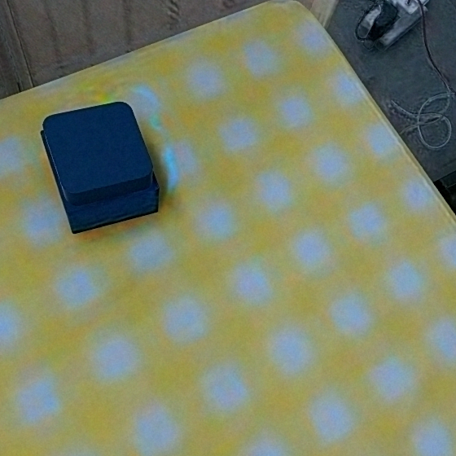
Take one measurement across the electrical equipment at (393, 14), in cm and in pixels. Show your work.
Physical span ~ 9.8 cm
Endpoints: (383, 2), (407, 31)
Span in the image = sqrt((407 - 383)**2 + (31 - 2)**2) = 38 px
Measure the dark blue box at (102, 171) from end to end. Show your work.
Physical span ~ 8.0 cm
Endpoints: (84, 108), (118, 222)
Span in the image = sqrt((118 - 84)**2 + (222 - 108)**2) = 119 px
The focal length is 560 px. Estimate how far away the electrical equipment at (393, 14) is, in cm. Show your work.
Depth = focal length * physical span / span in the image = 560 * 9.8 / 38 = 144.4 cm
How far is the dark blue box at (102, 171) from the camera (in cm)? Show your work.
Depth = focal length * physical span / span in the image = 560 * 8.0 / 119 = 37.6 cm
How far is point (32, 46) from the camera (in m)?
0.876
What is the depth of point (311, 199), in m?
0.455
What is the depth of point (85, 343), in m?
0.386
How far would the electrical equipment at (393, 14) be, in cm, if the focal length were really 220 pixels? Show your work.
Depth = focal length * physical span / span in the image = 220 * 9.8 / 38 = 56.7 cm
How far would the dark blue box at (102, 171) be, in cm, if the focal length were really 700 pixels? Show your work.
Depth = focal length * physical span / span in the image = 700 * 8.0 / 119 = 47.1 cm
